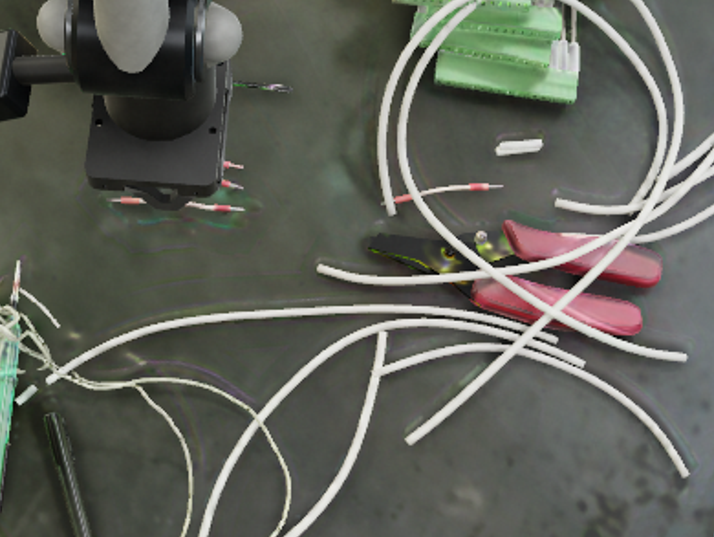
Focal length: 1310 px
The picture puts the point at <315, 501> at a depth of 711 millimetres.
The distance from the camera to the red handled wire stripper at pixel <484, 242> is 776 millimetres.
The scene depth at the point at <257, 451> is 719 millimetres.
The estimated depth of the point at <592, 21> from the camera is 818 millimetres.
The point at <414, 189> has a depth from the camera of 768 millimetres.
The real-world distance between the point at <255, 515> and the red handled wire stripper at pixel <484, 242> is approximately 210 millimetres.
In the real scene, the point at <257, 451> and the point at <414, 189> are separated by 178 millimetres, point to point.
